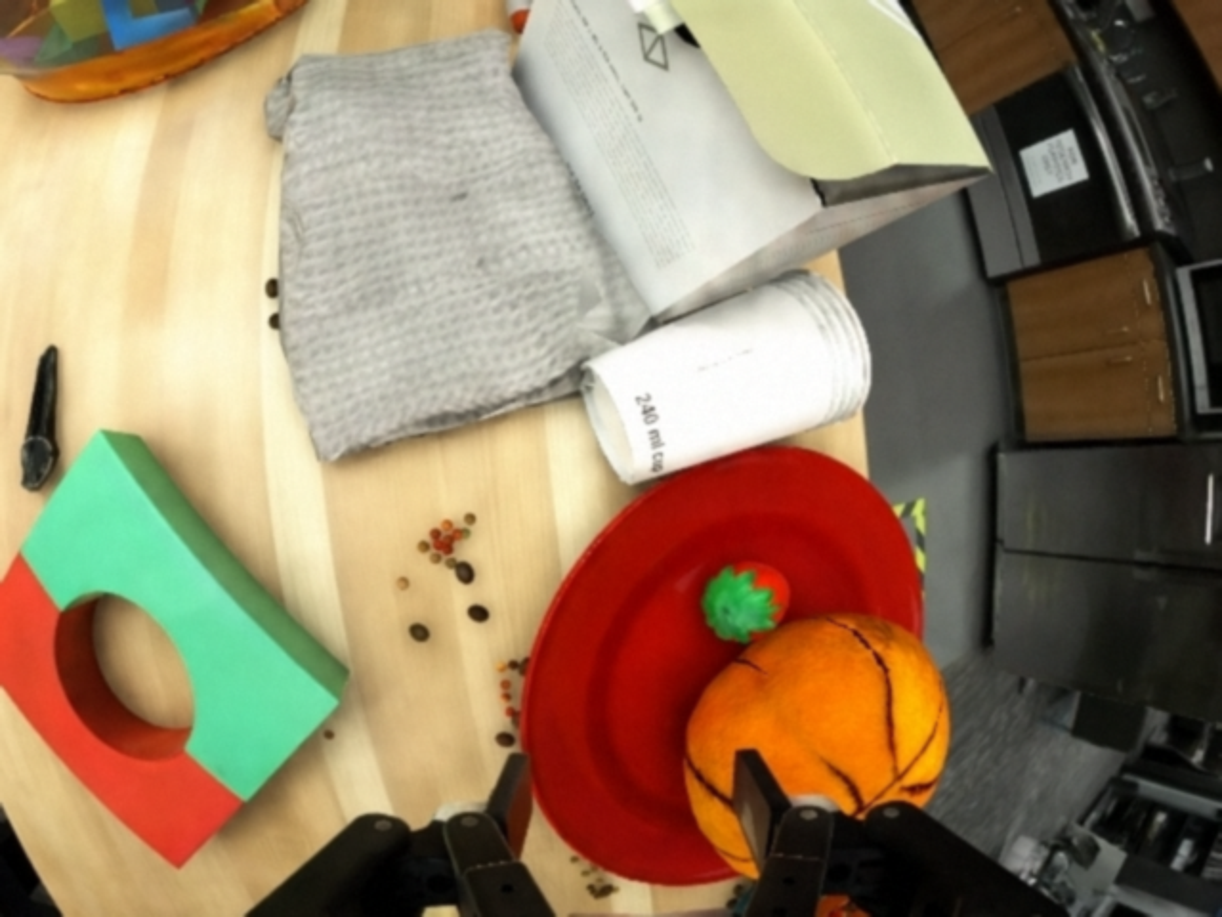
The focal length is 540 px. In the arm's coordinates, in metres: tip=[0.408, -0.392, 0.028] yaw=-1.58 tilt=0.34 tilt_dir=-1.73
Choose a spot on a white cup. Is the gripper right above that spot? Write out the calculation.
White cup: pixel (779, 377)
Going straight down, the gripper lands at: (562, 679)
Offset right in the image: about 0.079 m
Offset up in the image: about 0.132 m
Image right, in the arm's axes = (cos(yaw), sin(yaw)) = (cos(-1.58), sin(-1.58)) = (-0.009, -1.000)
Image up, in the arm's axes = (-sin(yaw), cos(yaw)) = (1.000, -0.009)
Move = offset right * image right + offset up * image up = 0.079 * (-0.009, -1.000) + 0.132 * (1.000, -0.009) = (0.131, -0.080) m
Goal = tip + move = (0.408, -0.392) + (0.131, -0.080) = (0.539, -0.472) m
Length of the move = sqrt(0.131^2 + (-0.080)^2) = 0.153 m
Lined up (within 0.02 m)? 0.153 >= 0.02, so no
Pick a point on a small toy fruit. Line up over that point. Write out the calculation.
Small toy fruit: pixel (747, 598)
Going straight down, the gripper lands at: (562, 679)
Offset right in the image: about 0.082 m
Offset up in the image: about 0.035 m
Image right, in the arm's axes = (cos(yaw), sin(yaw)) = (cos(-1.58), sin(-1.58)) = (-0.009, -1.000)
Image up, in the arm's axes = (-sin(yaw), cos(yaw)) = (1.000, -0.009)
Move = offset right * image right + offset up * image up = 0.082 * (-0.009, -1.000) + 0.035 * (1.000, -0.009) = (0.034, -0.082) m
Goal = tip + move = (0.408, -0.392) + (0.034, -0.082) = (0.442, -0.474) m
Length of the move = sqrt(0.034^2 + (-0.082)^2) = 0.089 m
Lined up before the move (within 0.02 m)? 0.089 >= 0.02, so no
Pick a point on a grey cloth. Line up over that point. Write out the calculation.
Grey cloth: pixel (405, 201)
Going straight down, the gripper lands at: (562, 679)
Offset right in the image: about -0.073 m
Offset up in the image: about 0.206 m
Image right, in the arm's axes = (cos(yaw), sin(yaw)) = (cos(-1.58), sin(-1.58)) = (-0.009, -1.000)
Image up, in the arm's axes = (-sin(yaw), cos(yaw)) = (1.000, -0.009)
Move = offset right * image right + offset up * image up = -0.073 * (-0.009, -1.000) + 0.206 * (1.000, -0.009) = (0.207, 0.071) m
Goal = tip + move = (0.408, -0.392) + (0.207, 0.071) = (0.615, -0.321) m
Length of the move = sqrt(0.207^2 + 0.071^2) = 0.219 m
Lined up before the move (within 0.02 m)? 0.219 >= 0.02, so no
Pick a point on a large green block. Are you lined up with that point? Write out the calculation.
Large green block: pixel (252, 639)
Going straight down, the gripper lands at: (562, 679)
Offset right in the image: about -0.130 m
Offset up in the image: about 0.028 m
Image right, in the arm's axes = (cos(yaw), sin(yaw)) = (cos(-1.58), sin(-1.58)) = (-0.009, -1.000)
Image up, in the arm's axes = (-sin(yaw), cos(yaw)) = (1.000, -0.009)
Move = offset right * image right + offset up * image up = -0.130 * (-0.009, -1.000) + 0.028 * (1.000, -0.009) = (0.029, 0.130) m
Goal = tip + move = (0.408, -0.392) + (0.029, 0.130) = (0.437, -0.262) m
Length of the move = sqrt(0.029^2 + 0.130^2) = 0.133 m
Lined up (within 0.02 m)? 0.133 >= 0.02, so no
